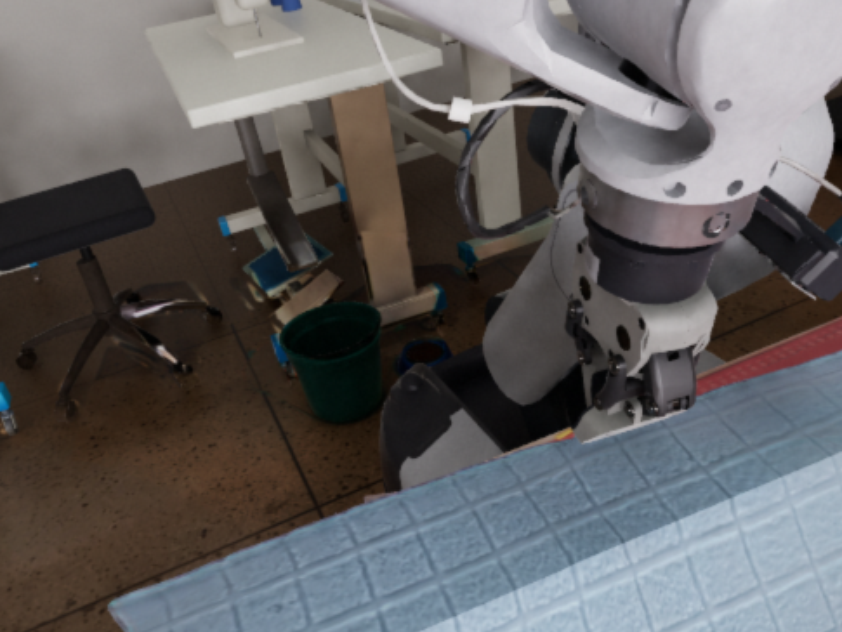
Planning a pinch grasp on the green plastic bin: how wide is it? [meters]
Around 0.21 m.

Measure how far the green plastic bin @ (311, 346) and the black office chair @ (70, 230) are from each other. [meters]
Around 0.66 m.

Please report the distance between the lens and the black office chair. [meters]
Around 1.83 m.

